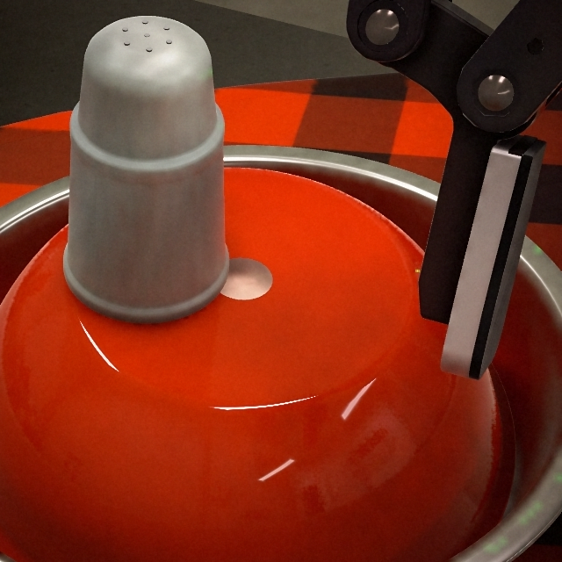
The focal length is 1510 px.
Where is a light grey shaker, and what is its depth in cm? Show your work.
Pixel: (175, 209)
Endpoints: (146, 15), (146, 324)
Apparent span = 324 - 15 = 309 px
Actual span ≈ 7.8 cm
Distance = focal length · actual span / apparent span = 1510 · 7.8 / 309 = 38.1 cm
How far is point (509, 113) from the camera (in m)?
0.223
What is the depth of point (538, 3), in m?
0.219
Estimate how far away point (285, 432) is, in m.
0.361
